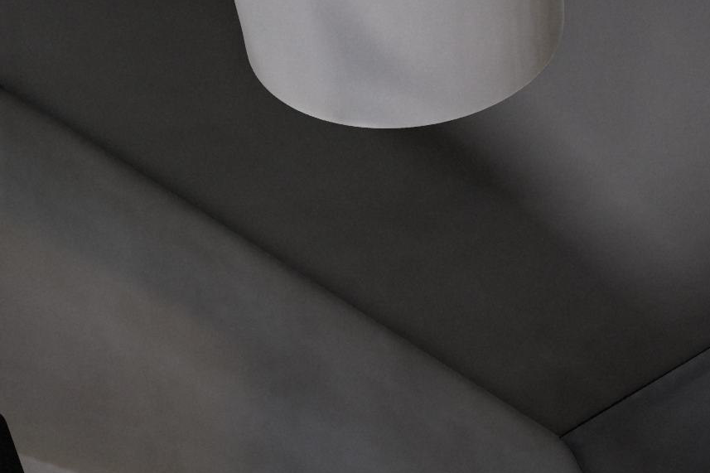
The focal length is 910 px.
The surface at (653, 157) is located 27.0 cm from the end effector's fingertips.
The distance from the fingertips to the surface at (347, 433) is 21.0 cm.
